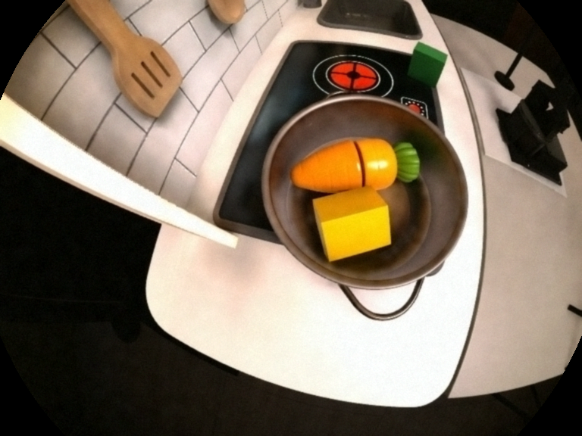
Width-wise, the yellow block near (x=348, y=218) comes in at 1.7 inches.
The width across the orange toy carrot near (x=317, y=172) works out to 1.2 inches.
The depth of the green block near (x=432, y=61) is 5.9 inches.
